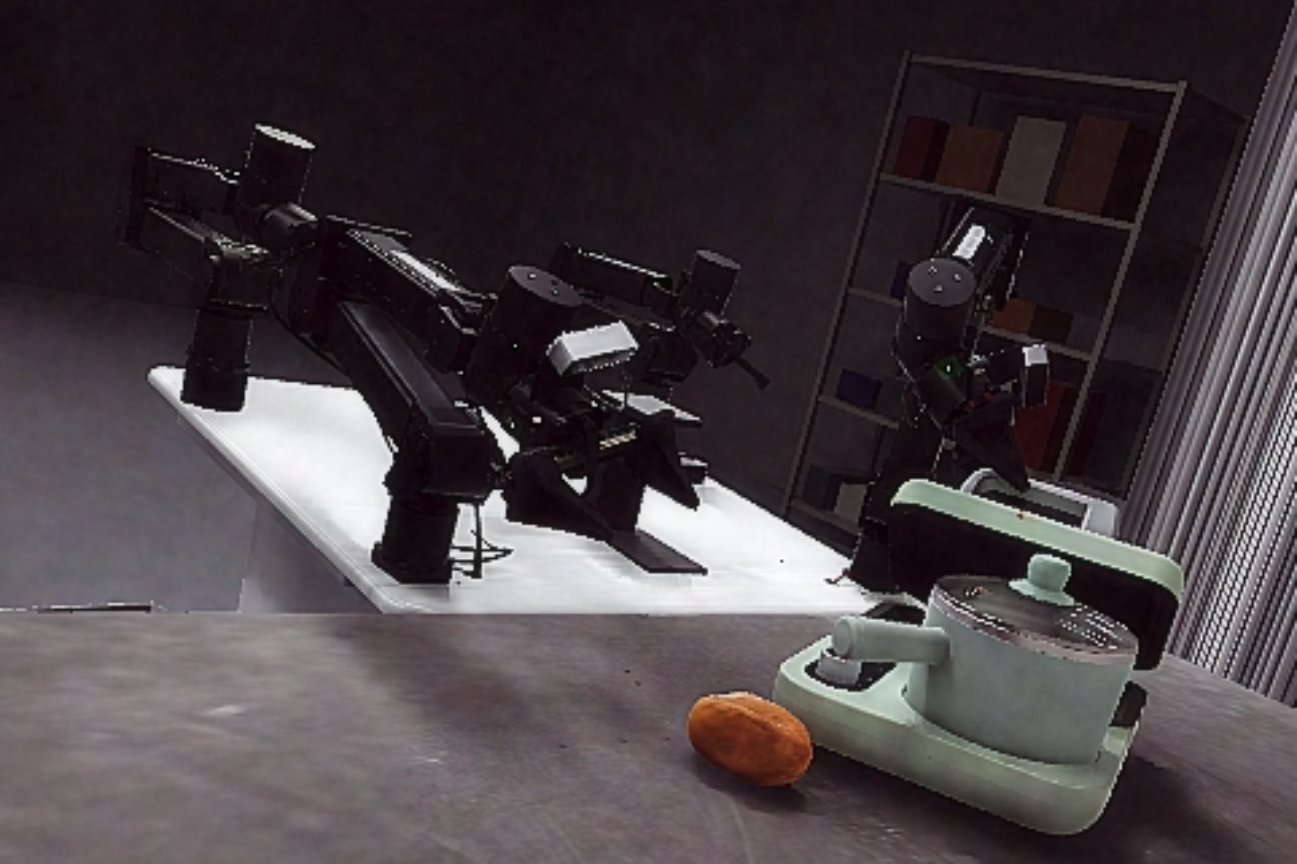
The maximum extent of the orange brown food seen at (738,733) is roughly 9.2 centimeters.
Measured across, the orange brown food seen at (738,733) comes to 5.6 centimeters.
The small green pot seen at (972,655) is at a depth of 97.3 centimeters.
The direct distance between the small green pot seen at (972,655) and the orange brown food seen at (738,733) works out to 17.9 centimeters.
